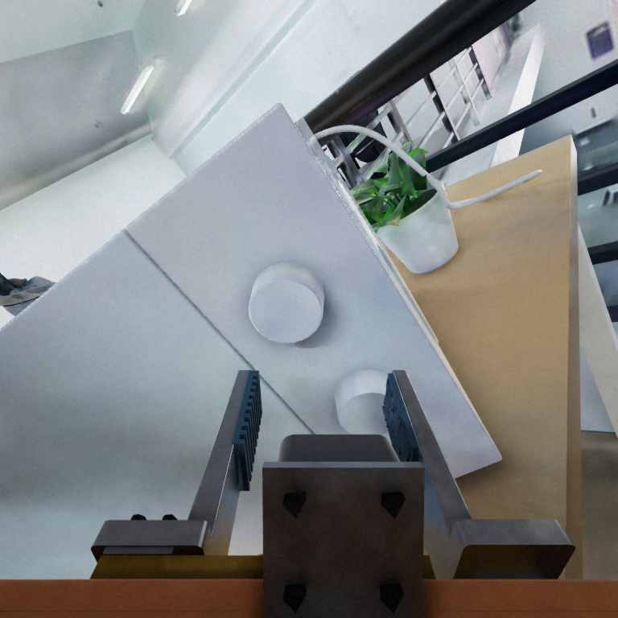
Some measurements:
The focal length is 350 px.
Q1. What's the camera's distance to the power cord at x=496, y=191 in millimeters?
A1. 429

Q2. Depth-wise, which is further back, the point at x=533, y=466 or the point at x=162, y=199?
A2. point at x=533, y=466

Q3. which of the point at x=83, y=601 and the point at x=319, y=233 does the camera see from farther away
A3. point at x=319, y=233

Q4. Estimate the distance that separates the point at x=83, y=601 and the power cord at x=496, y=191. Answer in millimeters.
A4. 493

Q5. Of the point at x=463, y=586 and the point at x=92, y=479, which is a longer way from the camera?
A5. point at x=92, y=479

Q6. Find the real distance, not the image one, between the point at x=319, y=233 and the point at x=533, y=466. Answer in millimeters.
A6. 215

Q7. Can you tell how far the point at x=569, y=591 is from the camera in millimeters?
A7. 72

